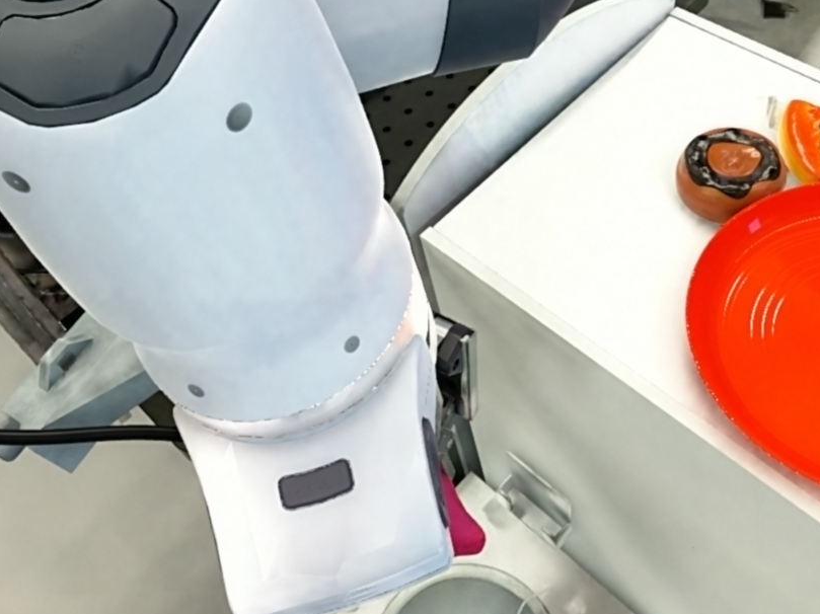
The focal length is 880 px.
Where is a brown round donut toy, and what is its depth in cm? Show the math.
Pixel: (746, 176)
Edges: (680, 197), (773, 143)
Size in the image = √((773 - 680)² + (197 - 143)²) = 108 px
Real size ≈ 5.9 cm
Depth = focal length × real size / size in the image = 880 × 5.9 / 108 = 48.1 cm
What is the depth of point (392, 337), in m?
0.26
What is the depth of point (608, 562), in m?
0.70
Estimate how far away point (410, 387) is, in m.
0.26
